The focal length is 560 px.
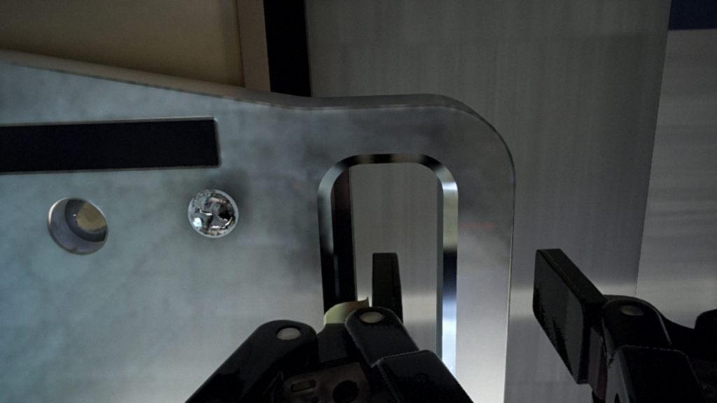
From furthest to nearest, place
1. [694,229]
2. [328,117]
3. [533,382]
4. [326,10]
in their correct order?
1. [533,382]
2. [694,229]
3. [326,10]
4. [328,117]

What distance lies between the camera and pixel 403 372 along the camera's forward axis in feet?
0.32

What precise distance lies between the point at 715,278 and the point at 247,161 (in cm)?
105.6

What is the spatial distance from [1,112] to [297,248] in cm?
7.9

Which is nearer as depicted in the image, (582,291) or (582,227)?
(582,291)

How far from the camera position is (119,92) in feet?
0.44

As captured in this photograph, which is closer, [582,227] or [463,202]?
[463,202]

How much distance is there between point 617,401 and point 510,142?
2.737 feet

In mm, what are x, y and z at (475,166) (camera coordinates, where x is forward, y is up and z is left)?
(139, 9, -29)

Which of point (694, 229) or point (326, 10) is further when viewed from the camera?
point (694, 229)

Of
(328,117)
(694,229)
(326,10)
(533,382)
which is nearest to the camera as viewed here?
(328,117)

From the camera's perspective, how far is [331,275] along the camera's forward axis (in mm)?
151

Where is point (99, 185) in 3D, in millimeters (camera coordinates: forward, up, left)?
(142, 4, 65)

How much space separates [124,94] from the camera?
0.442 ft

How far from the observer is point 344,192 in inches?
6.37

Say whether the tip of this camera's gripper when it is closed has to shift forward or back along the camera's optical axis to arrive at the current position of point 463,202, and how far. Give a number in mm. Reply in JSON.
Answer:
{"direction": "back", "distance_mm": 30}

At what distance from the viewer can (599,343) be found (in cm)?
12.6

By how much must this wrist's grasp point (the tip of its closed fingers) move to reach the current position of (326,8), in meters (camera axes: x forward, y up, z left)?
(0.673, 0.313, 0.080)

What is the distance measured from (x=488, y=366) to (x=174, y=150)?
3.99 inches

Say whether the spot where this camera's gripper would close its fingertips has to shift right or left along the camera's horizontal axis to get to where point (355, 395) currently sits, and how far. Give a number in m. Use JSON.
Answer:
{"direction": "left", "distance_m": 0.033}

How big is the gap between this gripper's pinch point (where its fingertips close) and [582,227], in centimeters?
84.4

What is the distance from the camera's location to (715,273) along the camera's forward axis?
0.96 meters

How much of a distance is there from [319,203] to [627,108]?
2.849 ft

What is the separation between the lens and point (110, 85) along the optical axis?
134 millimetres

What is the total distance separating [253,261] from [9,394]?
8.3 centimetres

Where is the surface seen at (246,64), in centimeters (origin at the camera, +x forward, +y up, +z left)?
(15.8, 3.9, 3.2)

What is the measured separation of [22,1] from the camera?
14.9 cm
